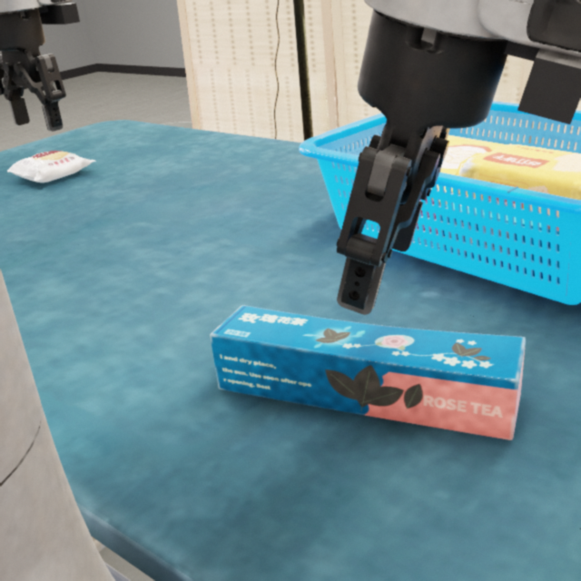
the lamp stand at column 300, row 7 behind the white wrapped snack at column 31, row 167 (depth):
37.3 centimetres
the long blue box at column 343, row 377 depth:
47.1 centimetres
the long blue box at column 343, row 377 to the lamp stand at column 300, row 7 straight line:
111.3 centimetres
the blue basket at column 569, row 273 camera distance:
56.5 centimetres
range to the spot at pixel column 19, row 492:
21.9 centimetres
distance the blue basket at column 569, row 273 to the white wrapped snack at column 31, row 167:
77.7 centimetres
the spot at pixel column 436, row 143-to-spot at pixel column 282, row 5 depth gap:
131.1 centimetres
